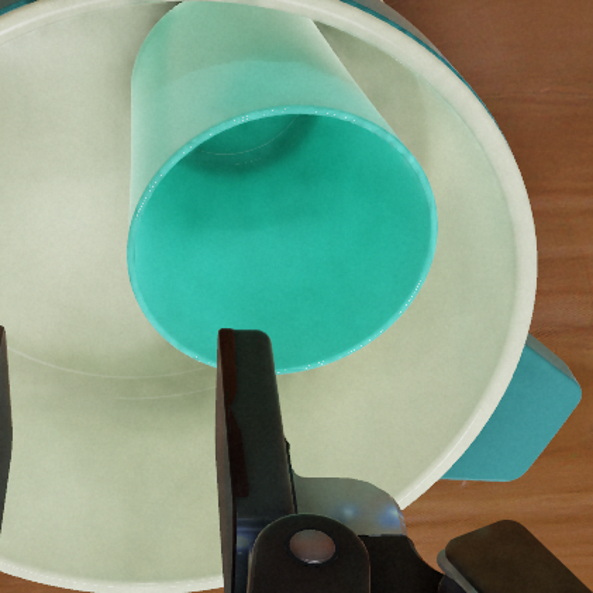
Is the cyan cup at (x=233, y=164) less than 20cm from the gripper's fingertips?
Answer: yes
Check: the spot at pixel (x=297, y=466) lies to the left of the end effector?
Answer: no
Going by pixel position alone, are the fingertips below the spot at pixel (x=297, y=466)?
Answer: no
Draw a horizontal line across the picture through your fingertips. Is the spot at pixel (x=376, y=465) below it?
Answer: yes
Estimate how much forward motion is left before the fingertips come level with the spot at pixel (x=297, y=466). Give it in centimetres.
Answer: 5.8cm
